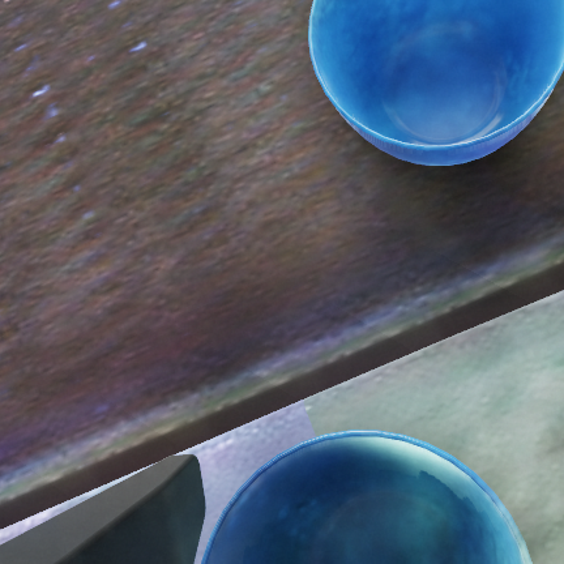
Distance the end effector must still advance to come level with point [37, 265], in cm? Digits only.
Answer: 18.2
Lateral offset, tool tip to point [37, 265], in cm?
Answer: left 16.1
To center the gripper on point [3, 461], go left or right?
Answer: left
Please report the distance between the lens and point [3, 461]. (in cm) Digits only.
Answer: 27.5
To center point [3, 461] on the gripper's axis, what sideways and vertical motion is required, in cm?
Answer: left 16.8, then down 8.1
